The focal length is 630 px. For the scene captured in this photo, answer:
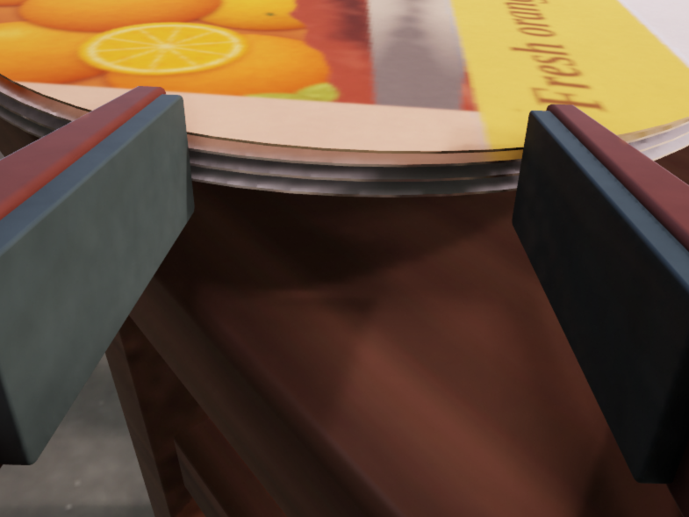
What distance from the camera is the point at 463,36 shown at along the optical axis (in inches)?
5.85

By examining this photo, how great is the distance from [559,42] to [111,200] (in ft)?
0.376

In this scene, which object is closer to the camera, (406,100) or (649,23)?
(406,100)

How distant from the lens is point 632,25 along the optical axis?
0.160m

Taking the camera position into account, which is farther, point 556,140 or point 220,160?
point 220,160

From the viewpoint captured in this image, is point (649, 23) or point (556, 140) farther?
point (649, 23)

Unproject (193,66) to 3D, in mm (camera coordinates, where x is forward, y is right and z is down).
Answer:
(128, -29, -38)

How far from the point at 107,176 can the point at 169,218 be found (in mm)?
23

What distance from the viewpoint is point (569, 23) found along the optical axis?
6.30 inches

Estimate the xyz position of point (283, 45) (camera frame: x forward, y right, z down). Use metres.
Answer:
(0.140, -0.013, -0.046)

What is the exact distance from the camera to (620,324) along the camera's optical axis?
2.37 inches

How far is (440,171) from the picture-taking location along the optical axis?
10.5 cm

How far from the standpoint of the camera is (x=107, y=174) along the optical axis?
0.072 meters

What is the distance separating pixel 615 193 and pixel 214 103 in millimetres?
72

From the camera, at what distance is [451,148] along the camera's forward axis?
0.330 feet

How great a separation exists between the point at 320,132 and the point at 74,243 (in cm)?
5.0

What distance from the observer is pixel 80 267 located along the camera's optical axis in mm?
65

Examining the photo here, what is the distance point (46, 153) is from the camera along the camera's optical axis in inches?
2.77

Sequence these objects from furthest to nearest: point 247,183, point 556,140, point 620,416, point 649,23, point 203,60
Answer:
point 649,23
point 203,60
point 247,183
point 556,140
point 620,416

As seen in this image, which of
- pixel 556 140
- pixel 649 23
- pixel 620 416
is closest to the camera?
pixel 620 416

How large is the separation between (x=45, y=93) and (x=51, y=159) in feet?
0.178

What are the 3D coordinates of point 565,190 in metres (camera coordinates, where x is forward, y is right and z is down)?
(0.079, 0.028, -0.009)

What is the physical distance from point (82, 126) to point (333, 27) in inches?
3.39
